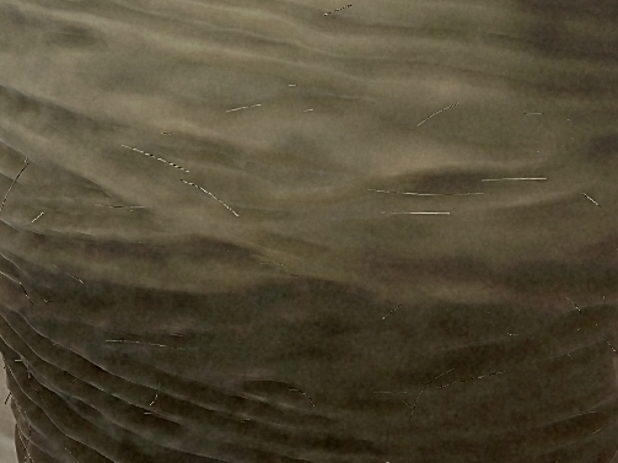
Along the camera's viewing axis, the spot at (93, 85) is 5.0 cm out.
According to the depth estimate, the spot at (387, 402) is 5.4 cm from the camera.
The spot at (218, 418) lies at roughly 5.5 cm from the camera.
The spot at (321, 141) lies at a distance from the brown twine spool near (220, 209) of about 0.8 cm.
